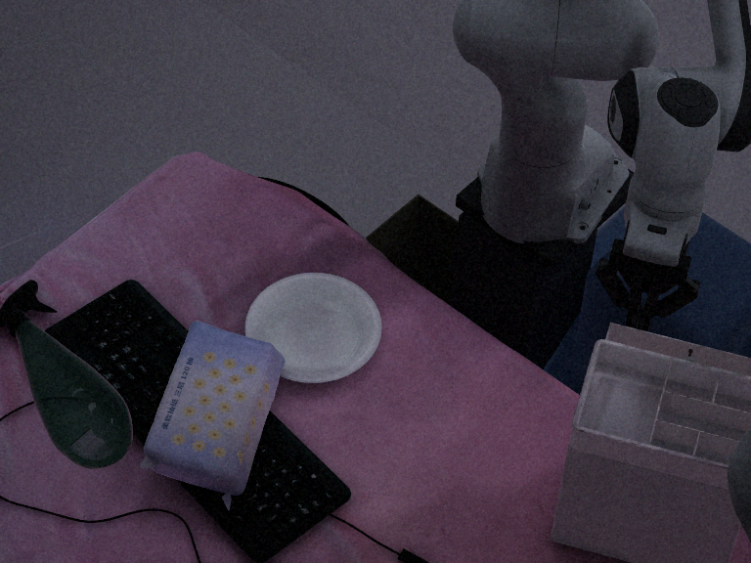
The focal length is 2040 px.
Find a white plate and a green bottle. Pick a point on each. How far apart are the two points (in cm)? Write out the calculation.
White plate: pixel (287, 317), depth: about 271.2 cm
Green bottle: pixel (61, 402), depth: about 252.1 cm
Offset in the image plane: about 29.0 cm
Depth offset = 271.2 - 252.1 = 19.1 cm
Total distance = sqrt(offset in the image plane^2 + depth offset^2) = sqrt(29.0^2 + 19.1^2) = 34.7 cm
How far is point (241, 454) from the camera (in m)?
2.50
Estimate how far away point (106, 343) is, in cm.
265.3
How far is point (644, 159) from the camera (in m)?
2.30
